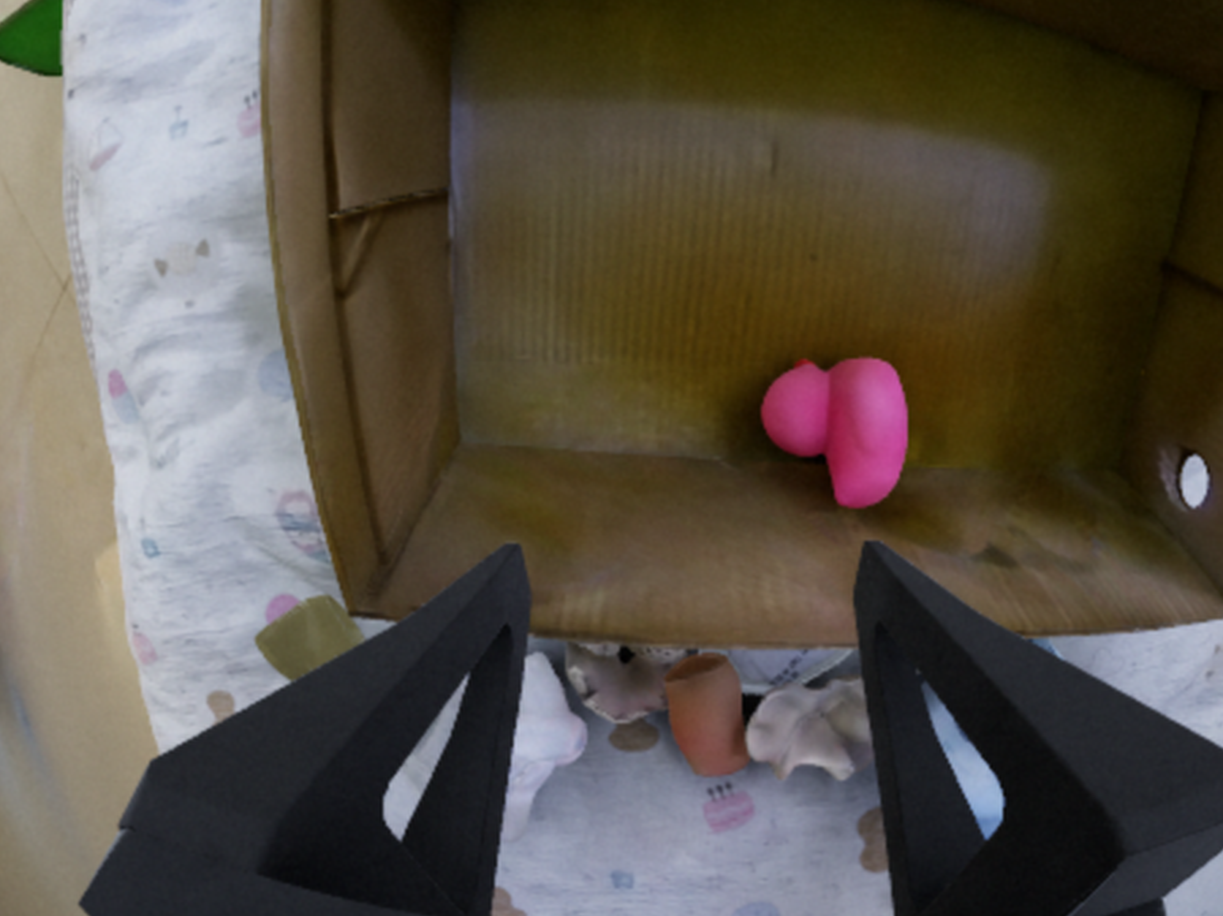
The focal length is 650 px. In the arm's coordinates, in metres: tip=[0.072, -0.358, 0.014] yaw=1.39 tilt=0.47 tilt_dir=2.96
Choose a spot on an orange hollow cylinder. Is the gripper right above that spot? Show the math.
Orange hollow cylinder: at (707, 718)
Where the gripper would land: (689, 489)
Offset right in the picture ≈ 0.006 m
Offset up in the picture ≈ -0.085 m
Picture right, in the arm's axes = (cos(yaw), sin(yaw)) = (cos(1.39), sin(1.39)) = (0.180, 0.984)
Picture up, in the arm's axes = (-sin(yaw), cos(yaw)) = (-0.984, 0.180)
Move = offset right × picture right + offset up × picture up = 0.006 × (0.180, 0.984) + (-0.085) × (-0.984, 0.180) = (0.085, -0.009) m
New position = tip + move = (0.072, -0.358) + (0.085, -0.009) = (0.157, -0.367) m
Distance to move = √(0.085² + (-0.009)²) = 0.085 m
Lined up (within 0.02 m)? 0.085 ≥ 0.02, so no
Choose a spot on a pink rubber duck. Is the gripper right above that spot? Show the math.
Pink rubber duck: at (794, 411)
Where the gripper would land: (689, 489)
Offset right in the picture ≈ 0.032 m
Offset up in the picture ≈ 0.025 m
Picture right, in the arm's axes = (cos(yaw), sin(yaw)) = (cos(1.39), sin(1.39)) = (0.180, 0.984)
Picture up, in the arm's axes = (-sin(yaw), cos(yaw)) = (-0.984, 0.180)
Move = offset right × picture right + offset up × picture up = 0.032 × (0.180, 0.984) + 0.025 × (-0.984, 0.180) = (-0.019, 0.036) m
New position = tip + move = (0.072, -0.358) + (-0.019, 0.036) = (0.053, -0.322) m
Distance to move = √((-0.019)² + 0.036²) = 0.041 m
Lined up (within 0.02 m)? 0.041 ≥ 0.02, so no
